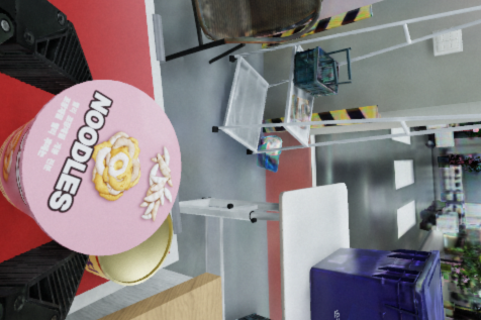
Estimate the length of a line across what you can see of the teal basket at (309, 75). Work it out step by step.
Actual size ≈ 30.2 cm
Opposite edges: (294, 72), (351, 71)
Apparent size = sqrt((351 - 294)^2 + (72 - 71)^2) = 57 px
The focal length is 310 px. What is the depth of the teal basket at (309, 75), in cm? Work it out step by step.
Depth = focal length * actual size / apparent size = 310 * 30.2 / 57 = 164.2 cm
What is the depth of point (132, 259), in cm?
25.3
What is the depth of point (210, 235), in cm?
176.4
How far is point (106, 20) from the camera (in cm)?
28.7
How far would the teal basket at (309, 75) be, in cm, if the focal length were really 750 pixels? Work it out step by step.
Depth = focal length * actual size / apparent size = 750 * 30.2 / 57 = 397.4 cm
